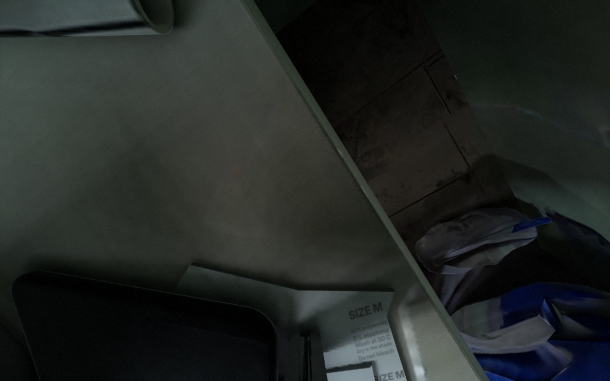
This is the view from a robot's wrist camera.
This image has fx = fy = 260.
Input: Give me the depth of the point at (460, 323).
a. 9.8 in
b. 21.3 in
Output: b
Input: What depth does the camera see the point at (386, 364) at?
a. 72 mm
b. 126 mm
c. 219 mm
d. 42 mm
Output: b
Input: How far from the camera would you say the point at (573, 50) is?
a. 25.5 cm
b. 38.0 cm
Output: b
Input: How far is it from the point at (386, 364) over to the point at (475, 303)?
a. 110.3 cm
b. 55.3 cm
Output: b
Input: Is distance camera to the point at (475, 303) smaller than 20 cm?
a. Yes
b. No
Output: b
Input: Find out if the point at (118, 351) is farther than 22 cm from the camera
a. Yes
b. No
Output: b
